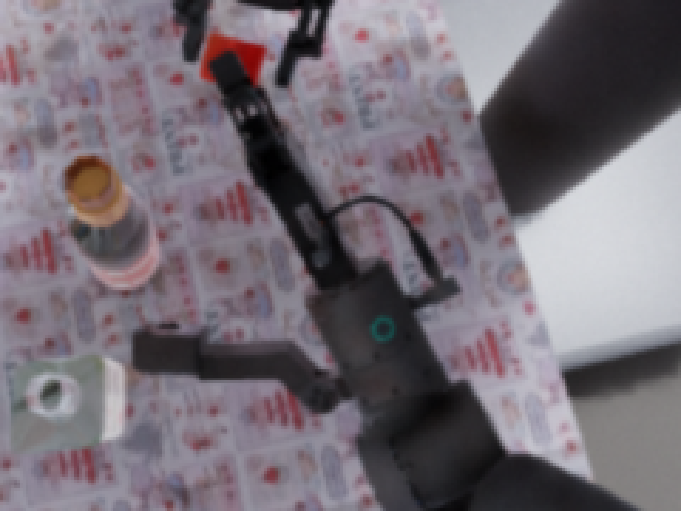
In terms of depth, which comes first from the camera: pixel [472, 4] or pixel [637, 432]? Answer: pixel [472, 4]
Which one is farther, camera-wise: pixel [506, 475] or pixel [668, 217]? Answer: pixel [668, 217]
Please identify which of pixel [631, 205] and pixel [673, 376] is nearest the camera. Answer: pixel [631, 205]
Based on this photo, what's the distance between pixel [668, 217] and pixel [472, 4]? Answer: about 0.333 metres
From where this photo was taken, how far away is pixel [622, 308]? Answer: about 1.100 metres
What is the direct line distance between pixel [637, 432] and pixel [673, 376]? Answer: about 0.093 metres
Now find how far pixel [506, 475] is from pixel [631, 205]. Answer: about 0.659 metres
